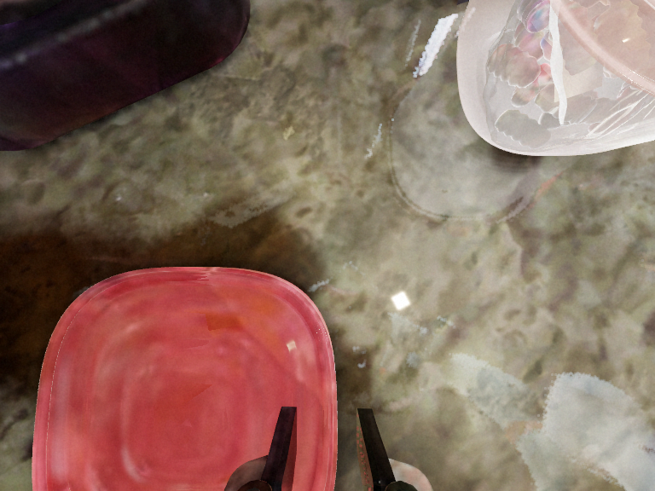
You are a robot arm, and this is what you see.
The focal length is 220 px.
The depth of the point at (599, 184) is 13.9 cm.
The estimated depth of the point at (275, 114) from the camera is 14.2 cm.
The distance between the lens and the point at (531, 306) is 13.3 cm.
